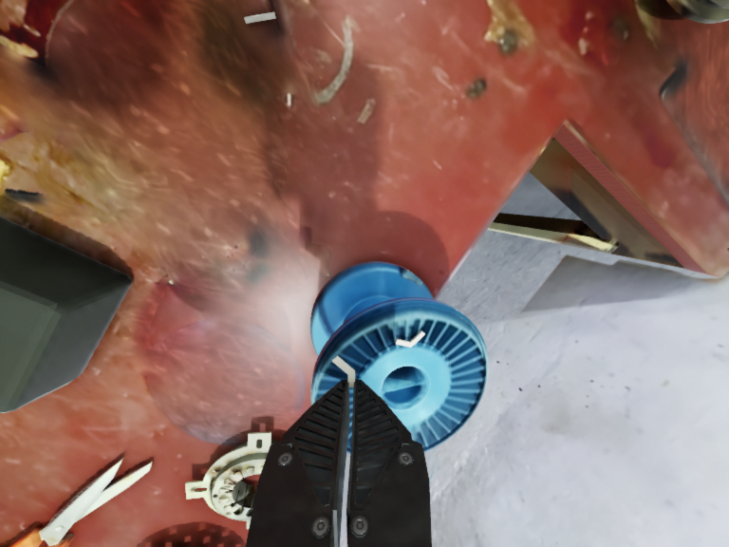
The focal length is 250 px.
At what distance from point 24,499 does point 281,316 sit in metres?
0.313

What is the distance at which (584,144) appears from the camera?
0.835 ft

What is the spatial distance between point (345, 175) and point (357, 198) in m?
0.022

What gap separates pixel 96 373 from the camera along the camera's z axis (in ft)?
0.750

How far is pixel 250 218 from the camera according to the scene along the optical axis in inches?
8.48

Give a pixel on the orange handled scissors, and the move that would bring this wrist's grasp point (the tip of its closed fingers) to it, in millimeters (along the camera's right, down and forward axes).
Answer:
(95,499), offset (-267, 157, 113)

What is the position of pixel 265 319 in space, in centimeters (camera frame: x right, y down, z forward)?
(-9.6, 4.4, 24.4)

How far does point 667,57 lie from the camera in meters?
0.244

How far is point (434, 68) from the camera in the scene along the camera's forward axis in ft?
0.686

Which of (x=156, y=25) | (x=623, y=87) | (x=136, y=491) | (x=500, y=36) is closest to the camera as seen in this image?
(x=156, y=25)

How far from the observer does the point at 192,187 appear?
0.659 feet

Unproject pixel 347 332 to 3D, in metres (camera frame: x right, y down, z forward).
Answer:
(-0.010, 0.037, 0.158)

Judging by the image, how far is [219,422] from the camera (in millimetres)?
267

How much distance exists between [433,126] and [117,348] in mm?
343

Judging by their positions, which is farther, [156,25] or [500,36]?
[500,36]

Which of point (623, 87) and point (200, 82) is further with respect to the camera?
point (623, 87)

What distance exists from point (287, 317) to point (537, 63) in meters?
0.324

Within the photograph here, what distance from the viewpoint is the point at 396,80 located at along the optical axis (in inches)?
8.12
